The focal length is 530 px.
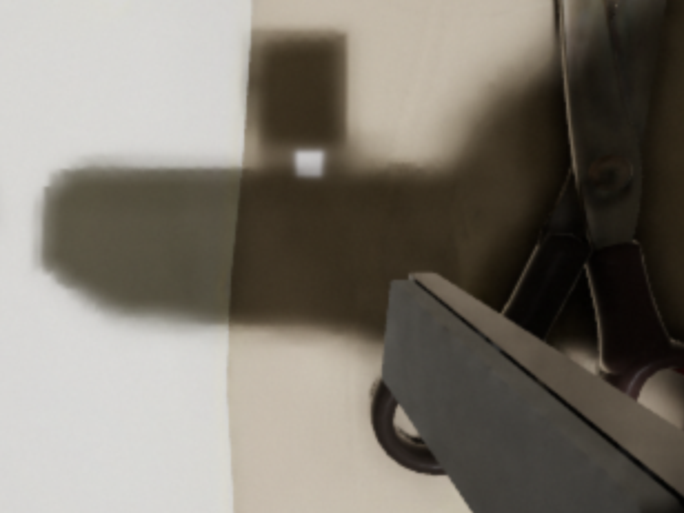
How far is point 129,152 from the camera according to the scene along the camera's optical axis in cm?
15.8

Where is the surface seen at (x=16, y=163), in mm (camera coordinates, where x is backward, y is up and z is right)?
(-154, 32, -111)

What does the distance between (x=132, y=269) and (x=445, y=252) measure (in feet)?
0.32

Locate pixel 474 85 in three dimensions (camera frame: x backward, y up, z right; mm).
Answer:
(-166, 49, 32)

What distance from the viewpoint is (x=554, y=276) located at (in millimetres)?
170

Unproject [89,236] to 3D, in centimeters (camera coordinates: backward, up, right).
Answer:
(-16.2, 0.7, -8.7)

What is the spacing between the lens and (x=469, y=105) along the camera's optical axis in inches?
6.60

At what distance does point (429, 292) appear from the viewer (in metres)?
0.08

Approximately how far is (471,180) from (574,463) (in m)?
0.13

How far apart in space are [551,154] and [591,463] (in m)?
0.14

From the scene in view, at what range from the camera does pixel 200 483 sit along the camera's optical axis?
0.606 feet

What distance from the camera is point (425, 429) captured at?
7.9 cm

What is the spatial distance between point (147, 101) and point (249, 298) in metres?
0.07

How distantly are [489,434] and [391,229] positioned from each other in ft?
0.37

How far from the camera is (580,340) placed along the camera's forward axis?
7.30 inches

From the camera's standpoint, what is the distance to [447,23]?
162 millimetres

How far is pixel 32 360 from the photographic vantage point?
0.557ft
